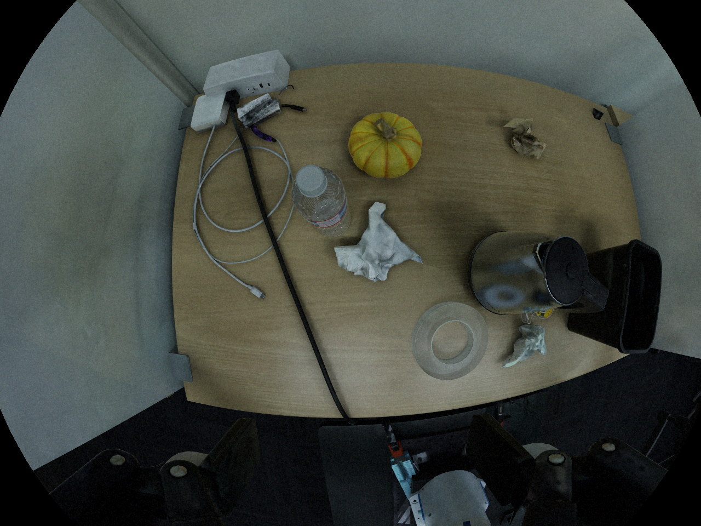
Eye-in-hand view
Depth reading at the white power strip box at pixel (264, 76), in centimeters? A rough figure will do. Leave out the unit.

40

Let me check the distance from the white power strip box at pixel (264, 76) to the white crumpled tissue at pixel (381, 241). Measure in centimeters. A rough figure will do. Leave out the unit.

39

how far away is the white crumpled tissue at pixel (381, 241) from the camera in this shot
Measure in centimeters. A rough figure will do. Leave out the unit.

40

